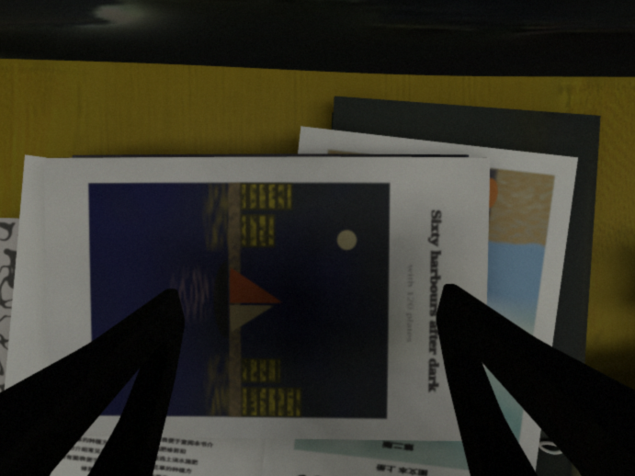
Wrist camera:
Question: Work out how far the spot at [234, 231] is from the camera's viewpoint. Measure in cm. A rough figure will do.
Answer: Approximately 21 cm

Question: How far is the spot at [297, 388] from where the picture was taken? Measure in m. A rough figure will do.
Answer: Approximately 0.21 m

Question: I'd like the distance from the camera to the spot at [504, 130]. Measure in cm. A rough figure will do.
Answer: Approximately 27 cm

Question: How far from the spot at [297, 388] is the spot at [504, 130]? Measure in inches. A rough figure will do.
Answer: Approximately 8 in

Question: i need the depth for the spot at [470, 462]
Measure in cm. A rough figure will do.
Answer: Approximately 10 cm

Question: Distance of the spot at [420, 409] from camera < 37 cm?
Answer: Yes

